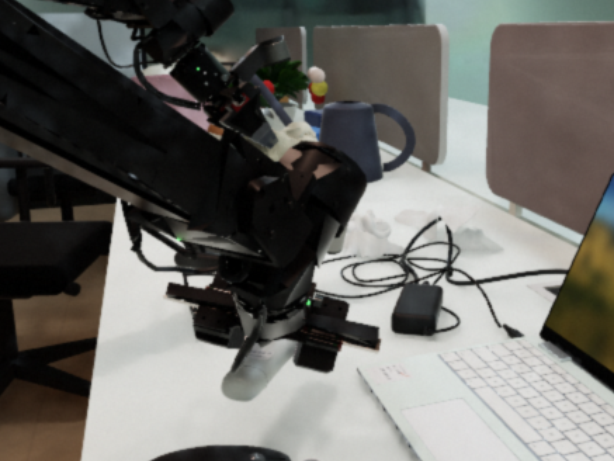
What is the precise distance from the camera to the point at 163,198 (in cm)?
35.7

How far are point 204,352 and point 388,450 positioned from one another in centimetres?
26.7

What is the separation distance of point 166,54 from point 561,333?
550 mm

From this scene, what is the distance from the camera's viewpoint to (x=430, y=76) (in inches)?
63.24

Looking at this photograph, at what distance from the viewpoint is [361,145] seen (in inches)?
61.65

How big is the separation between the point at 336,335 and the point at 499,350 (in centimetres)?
25.7

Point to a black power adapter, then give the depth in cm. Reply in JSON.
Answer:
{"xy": [410, 307], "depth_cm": 81.9}

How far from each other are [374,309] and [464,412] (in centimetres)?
26.8

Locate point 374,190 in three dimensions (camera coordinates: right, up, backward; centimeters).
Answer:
(14.7, 8.7, -151.8)

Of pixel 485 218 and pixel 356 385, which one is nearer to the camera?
pixel 356 385

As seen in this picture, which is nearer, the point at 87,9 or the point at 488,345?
the point at 488,345

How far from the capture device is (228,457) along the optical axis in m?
0.531

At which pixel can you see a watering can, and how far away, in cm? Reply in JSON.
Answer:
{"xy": [351, 117], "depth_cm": 155.3}

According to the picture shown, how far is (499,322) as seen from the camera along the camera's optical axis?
2.732 ft

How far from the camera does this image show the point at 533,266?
1.020 meters

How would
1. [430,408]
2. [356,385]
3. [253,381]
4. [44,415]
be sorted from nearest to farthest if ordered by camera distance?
[253,381]
[430,408]
[356,385]
[44,415]

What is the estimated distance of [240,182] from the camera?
394mm

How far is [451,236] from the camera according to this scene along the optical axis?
1068mm

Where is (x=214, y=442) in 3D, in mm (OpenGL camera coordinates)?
(-78, -180, -617)

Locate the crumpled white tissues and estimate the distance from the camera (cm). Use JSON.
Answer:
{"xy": [477, 239], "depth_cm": 109.7}
